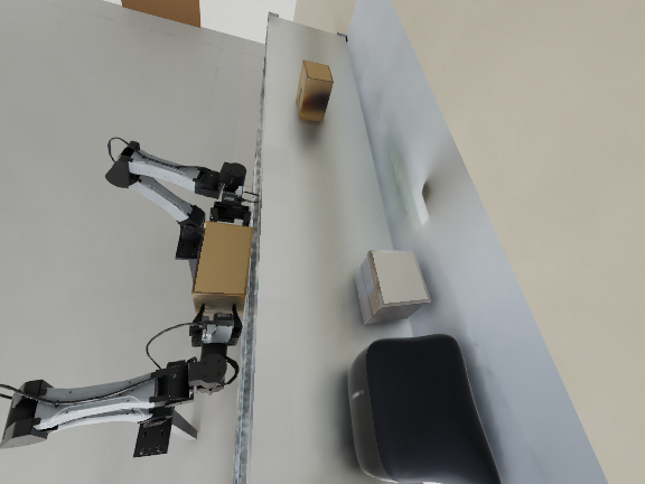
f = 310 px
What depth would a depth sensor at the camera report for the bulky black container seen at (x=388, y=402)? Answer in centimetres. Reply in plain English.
The depth is 48.3 centimeters.
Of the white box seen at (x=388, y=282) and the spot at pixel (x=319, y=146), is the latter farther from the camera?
yep
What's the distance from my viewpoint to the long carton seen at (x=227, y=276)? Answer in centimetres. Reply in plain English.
Depth: 82.0 centimeters.
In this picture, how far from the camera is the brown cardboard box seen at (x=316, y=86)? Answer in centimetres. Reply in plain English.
Around 101.7 centimeters.
